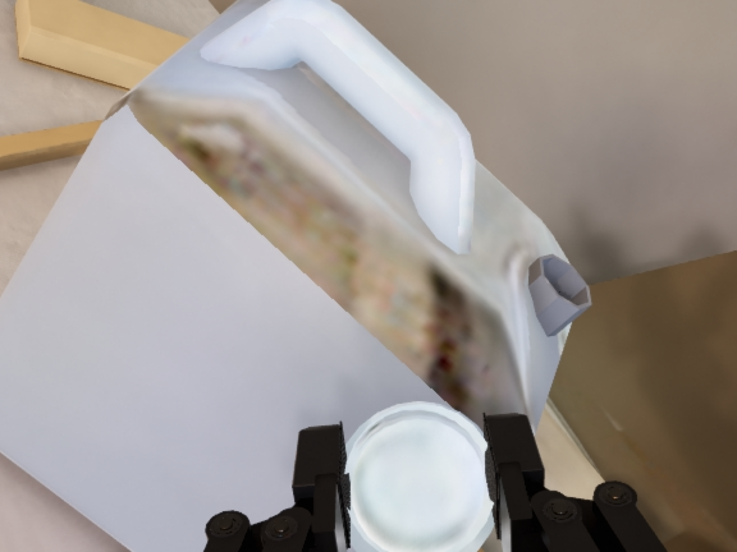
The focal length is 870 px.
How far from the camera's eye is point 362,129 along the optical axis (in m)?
0.29

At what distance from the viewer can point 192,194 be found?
0.26m

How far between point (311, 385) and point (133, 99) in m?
0.10

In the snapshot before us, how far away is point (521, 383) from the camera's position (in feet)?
0.88

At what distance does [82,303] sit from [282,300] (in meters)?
0.08

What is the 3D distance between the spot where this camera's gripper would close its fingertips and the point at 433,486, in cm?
3.7

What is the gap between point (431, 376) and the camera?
10.14 inches

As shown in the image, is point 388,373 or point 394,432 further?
point 388,373

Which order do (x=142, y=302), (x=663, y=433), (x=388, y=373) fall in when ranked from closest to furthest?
(x=388, y=373) < (x=142, y=302) < (x=663, y=433)

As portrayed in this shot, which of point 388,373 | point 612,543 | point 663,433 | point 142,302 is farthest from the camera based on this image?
point 663,433

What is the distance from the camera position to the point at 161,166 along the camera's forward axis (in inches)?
10.22

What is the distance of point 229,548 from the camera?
0.14 meters

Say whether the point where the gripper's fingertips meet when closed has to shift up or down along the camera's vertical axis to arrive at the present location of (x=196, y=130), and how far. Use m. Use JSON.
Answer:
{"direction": "up", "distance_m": 0.077}

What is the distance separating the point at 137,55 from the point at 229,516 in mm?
478

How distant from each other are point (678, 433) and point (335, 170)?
93.6 centimetres

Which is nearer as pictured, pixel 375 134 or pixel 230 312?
pixel 230 312

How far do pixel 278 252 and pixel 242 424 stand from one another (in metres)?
0.07

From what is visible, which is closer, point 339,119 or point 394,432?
point 394,432

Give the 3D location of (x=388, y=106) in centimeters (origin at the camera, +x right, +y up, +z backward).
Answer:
(0.6, 5.4, -27.5)

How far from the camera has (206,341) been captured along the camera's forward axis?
28.2cm

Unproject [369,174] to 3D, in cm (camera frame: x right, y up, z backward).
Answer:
(0.0, 3.2, -27.6)

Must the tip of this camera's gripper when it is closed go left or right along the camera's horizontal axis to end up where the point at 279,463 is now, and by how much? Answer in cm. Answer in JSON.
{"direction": "left", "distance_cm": 3.9}

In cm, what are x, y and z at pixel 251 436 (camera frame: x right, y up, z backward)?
(-3.9, -5.4, -29.3)

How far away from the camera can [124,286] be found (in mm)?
286

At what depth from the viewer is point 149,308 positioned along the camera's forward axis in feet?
0.94

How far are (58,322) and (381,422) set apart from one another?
0.560ft

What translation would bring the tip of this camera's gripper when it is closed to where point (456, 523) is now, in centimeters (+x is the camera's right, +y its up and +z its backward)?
(1.2, -2.5, -3.0)
